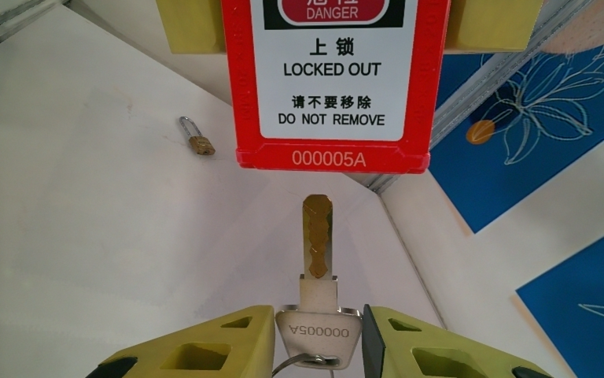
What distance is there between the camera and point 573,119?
23.91 inches

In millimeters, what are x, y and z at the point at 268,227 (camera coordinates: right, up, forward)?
(-46, -53, 478)

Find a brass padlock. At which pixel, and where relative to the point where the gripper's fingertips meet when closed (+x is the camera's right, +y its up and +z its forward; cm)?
(196, 142), offset (-15.1, 9.8, 39.3)

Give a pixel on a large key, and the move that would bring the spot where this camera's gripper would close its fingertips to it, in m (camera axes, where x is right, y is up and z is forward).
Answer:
[318,294], offset (0.000, 0.008, -0.007)

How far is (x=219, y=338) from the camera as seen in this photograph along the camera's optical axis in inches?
2.78

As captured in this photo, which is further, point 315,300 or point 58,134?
point 58,134

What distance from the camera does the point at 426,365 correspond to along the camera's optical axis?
0.069m

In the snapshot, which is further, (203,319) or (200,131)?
(200,131)

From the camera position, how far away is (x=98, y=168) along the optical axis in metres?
0.357

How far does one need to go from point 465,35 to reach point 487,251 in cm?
65.4

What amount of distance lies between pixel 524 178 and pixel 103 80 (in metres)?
0.697

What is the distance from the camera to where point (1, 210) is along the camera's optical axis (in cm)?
26.7

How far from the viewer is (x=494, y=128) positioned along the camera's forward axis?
726 millimetres

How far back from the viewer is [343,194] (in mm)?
737

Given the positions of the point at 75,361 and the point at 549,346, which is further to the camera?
the point at 549,346

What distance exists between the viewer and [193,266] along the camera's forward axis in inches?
13.71

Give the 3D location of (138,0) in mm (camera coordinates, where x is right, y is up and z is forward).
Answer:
(-276, 317, 590)

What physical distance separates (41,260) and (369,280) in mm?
432

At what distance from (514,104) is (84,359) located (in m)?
0.802
